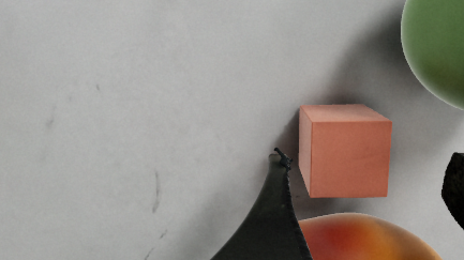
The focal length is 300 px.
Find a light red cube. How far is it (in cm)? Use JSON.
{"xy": [344, 148], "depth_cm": 12.7}
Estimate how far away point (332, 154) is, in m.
0.127
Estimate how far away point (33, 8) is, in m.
0.151
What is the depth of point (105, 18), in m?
0.152
